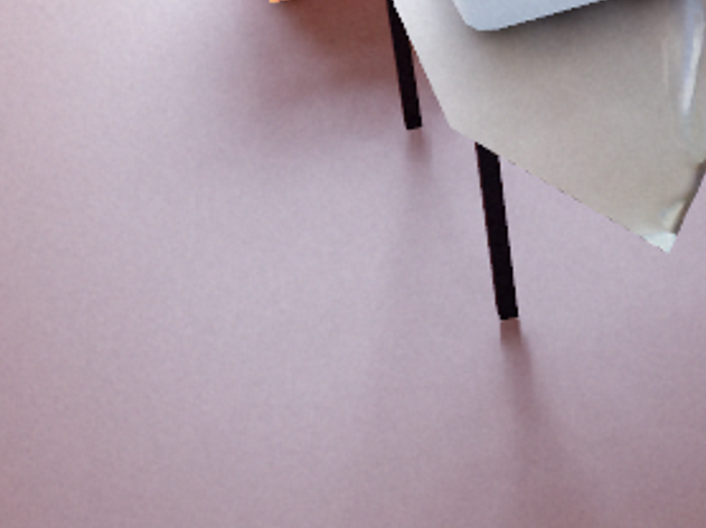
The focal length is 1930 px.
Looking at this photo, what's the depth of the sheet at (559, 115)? 1.88 metres
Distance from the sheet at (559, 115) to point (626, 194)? 0.15 metres
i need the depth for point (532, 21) 2.02 metres
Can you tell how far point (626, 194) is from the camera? 1.77 metres
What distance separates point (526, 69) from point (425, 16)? 0.16 metres
